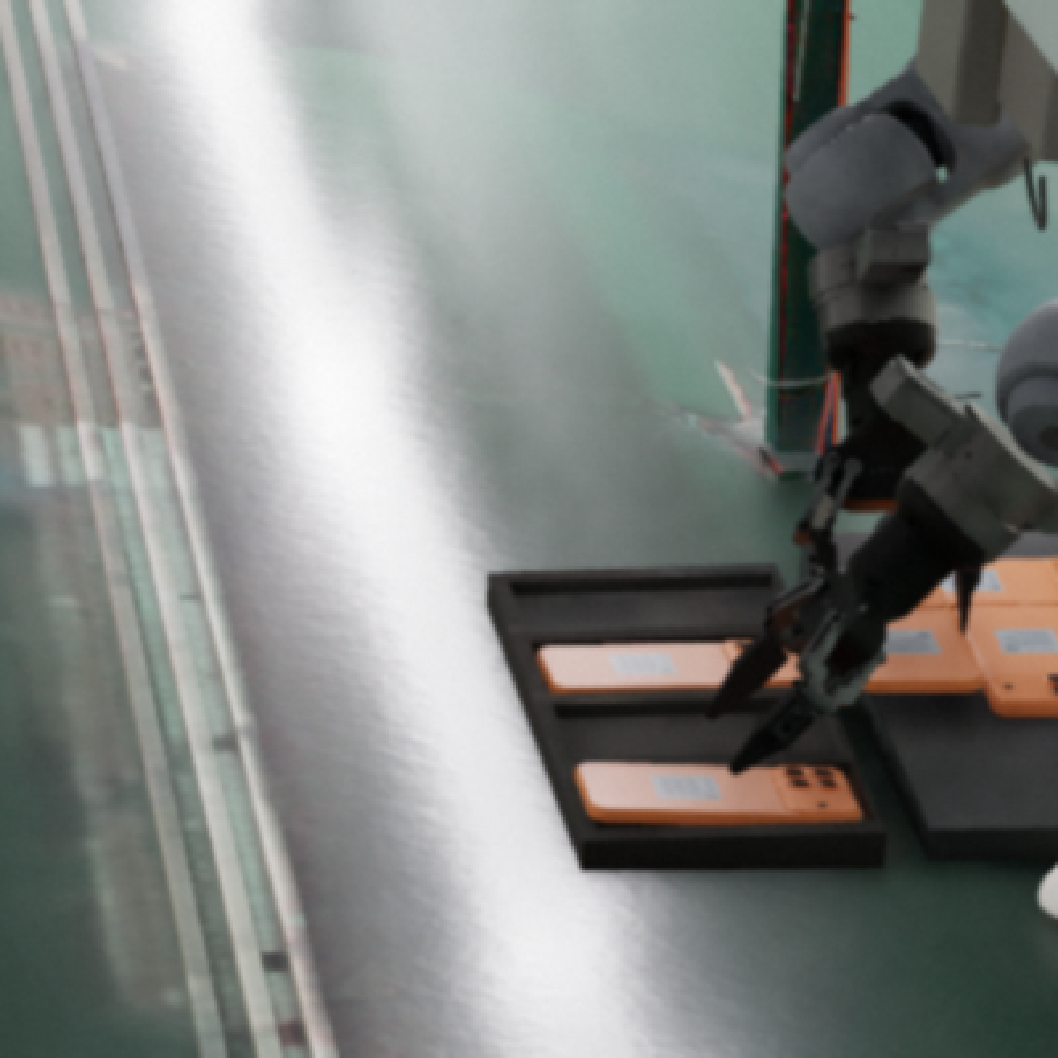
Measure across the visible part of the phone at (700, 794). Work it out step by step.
Physical size ≈ 16.3 cm
Endpoints: (579, 791), (853, 798)
Size in pixels = √((853 - 579)² + (798 - 791)²) = 274 px
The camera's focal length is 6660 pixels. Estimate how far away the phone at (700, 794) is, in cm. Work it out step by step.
Depth = focal length · physical size / size in pixels = 6660 · 16.3 / 274 = 396.2 cm
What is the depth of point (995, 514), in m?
3.865
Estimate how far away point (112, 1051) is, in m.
3.587
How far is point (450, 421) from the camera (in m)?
4.645
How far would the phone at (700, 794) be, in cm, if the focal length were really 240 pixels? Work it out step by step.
Depth = focal length · physical size / size in pixels = 240 · 16.3 / 274 = 14.3 cm
